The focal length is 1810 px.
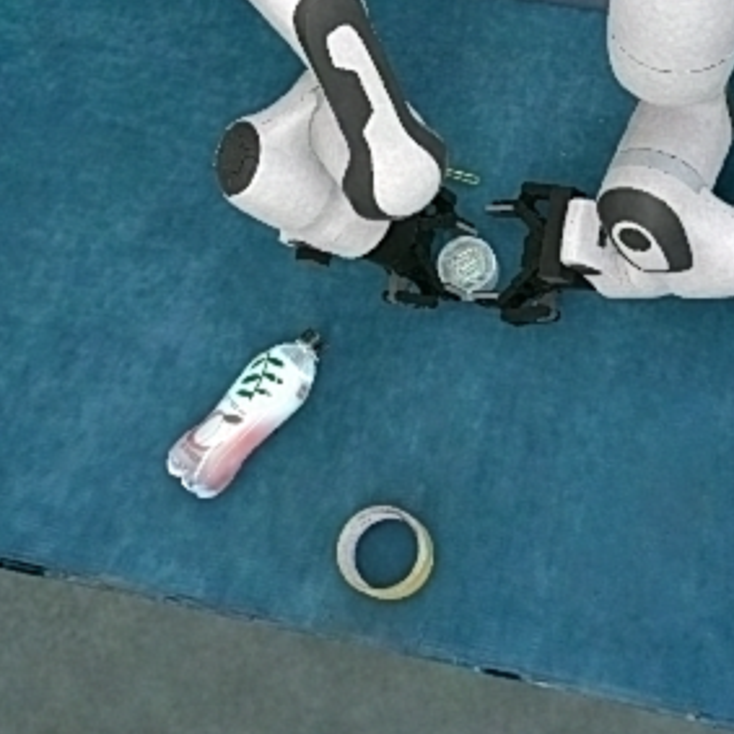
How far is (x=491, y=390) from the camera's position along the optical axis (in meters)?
1.89

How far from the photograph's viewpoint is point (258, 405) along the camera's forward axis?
1.87 metres

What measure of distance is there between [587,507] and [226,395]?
0.39m

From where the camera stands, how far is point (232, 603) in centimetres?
190.4

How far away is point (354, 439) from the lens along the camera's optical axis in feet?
6.28

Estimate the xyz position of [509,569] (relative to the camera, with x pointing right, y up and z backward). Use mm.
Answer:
(146, -206, -1854)

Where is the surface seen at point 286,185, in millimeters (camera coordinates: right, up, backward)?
(-73, 165, -1641)

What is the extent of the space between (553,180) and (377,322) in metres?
0.24

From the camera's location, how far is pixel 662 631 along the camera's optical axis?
1812 mm

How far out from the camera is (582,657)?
1823 mm

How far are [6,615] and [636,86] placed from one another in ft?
5.33

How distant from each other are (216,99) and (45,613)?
3.378ft

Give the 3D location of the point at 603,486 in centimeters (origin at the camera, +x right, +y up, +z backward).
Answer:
(24.2, -12.2, -185.2)

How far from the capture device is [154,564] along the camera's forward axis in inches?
75.93

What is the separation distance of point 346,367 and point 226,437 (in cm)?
15.2

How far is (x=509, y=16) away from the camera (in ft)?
6.47

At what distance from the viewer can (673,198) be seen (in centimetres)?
161.1
